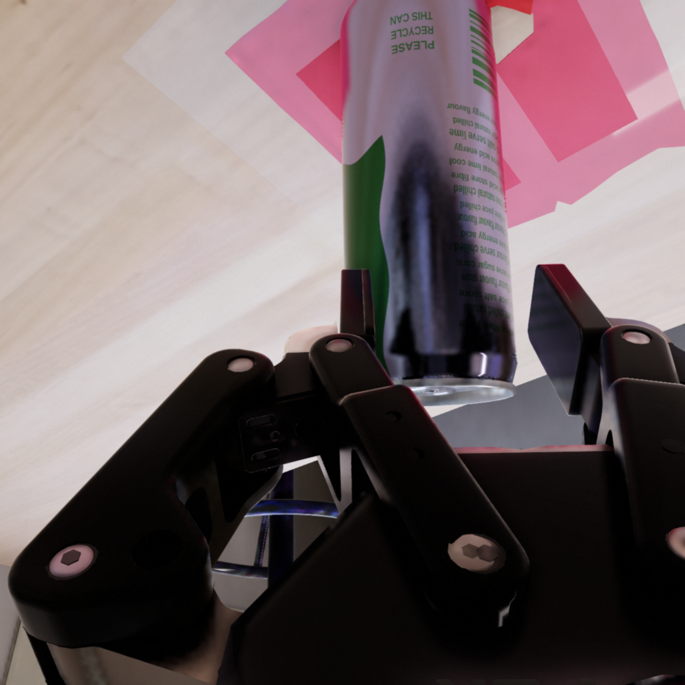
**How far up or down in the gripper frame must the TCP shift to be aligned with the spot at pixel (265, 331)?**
12.1 cm down.

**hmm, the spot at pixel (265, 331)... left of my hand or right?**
Left.

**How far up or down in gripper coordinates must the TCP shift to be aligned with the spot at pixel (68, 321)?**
11.0 cm down.

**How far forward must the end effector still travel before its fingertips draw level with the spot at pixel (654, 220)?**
About 16.2 cm.

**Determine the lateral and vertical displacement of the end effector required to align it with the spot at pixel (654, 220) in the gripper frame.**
13.0 cm right / 3.6 cm down.

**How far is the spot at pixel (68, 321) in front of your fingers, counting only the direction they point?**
About 18.9 cm.

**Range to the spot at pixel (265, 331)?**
About 40.1 cm.

